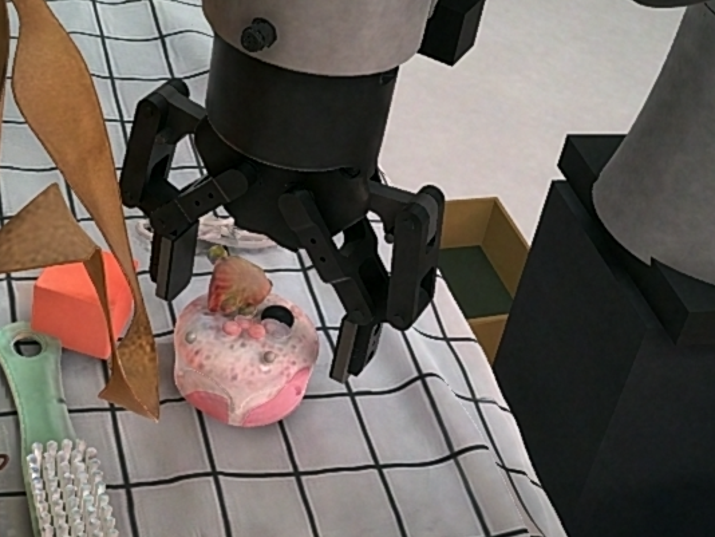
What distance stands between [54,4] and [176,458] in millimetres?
413

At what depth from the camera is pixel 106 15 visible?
92.4 centimetres

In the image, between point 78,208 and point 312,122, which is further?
point 78,208

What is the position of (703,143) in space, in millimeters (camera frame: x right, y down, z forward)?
(184, -66, 746)

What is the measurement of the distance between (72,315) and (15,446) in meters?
0.070

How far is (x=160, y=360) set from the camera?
67.0cm

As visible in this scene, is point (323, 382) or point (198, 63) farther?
point (198, 63)

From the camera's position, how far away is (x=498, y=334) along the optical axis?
53.11 inches

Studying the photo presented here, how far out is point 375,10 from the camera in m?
0.508

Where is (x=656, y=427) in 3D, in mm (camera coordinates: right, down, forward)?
(176, 94, 825)

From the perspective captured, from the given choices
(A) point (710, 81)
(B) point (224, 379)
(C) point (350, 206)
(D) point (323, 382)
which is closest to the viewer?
(C) point (350, 206)

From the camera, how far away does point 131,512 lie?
59.5 cm

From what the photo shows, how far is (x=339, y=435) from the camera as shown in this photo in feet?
2.141

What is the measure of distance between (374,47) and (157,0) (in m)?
0.456

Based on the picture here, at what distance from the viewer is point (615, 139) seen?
0.874 m

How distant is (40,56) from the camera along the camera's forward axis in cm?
42.6

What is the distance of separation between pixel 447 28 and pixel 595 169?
0.906 ft
